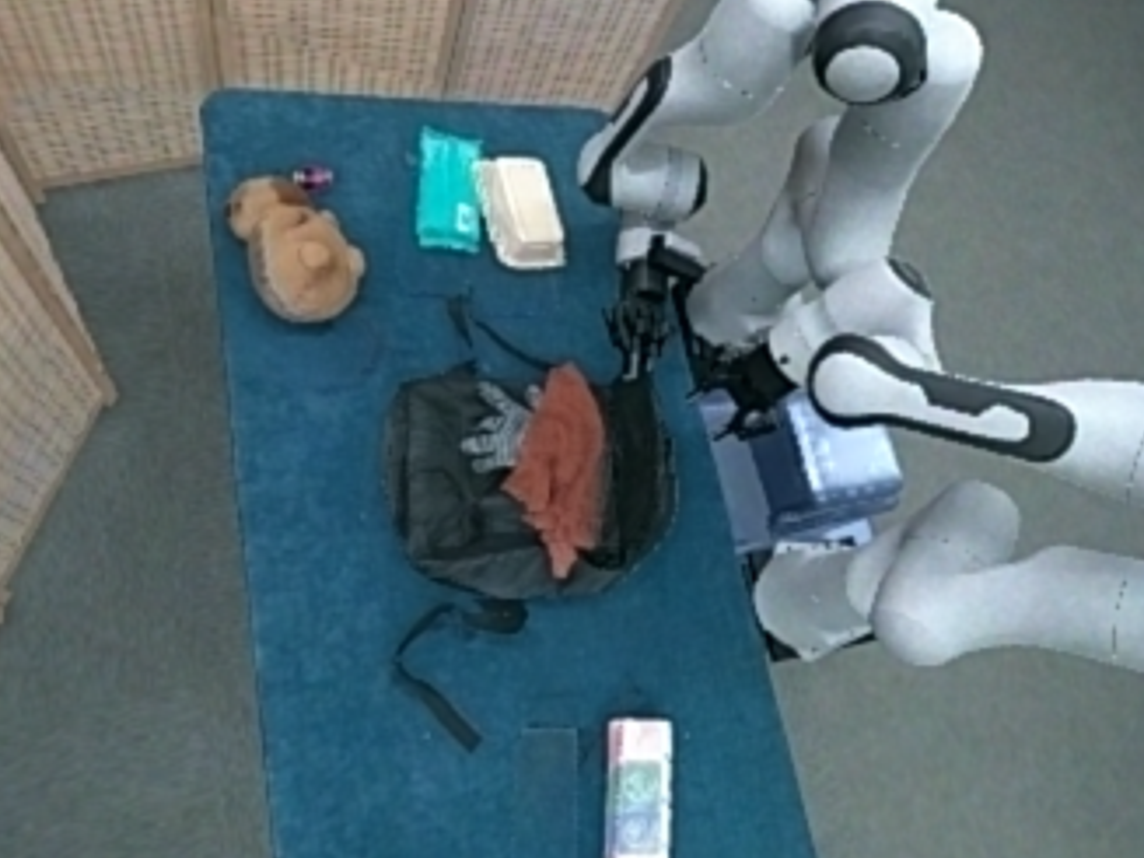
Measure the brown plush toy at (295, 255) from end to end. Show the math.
Real size ≈ 20.3 cm
Edge pixels: (241, 185), (339, 311)
Size in pixels = √((339 - 241)² + (311 - 185)²) = 160 px
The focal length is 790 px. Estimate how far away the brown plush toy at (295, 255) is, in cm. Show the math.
Depth = focal length · real size / size in pixels = 790 · 20.3 / 160 = 100.2 cm
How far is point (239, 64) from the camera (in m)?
1.640
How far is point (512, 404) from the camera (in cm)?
112.6
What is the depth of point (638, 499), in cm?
110.9
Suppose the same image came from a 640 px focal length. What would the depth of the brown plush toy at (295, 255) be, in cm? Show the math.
Depth = focal length · real size / size in pixels = 640 · 20.3 / 160 = 81.2 cm
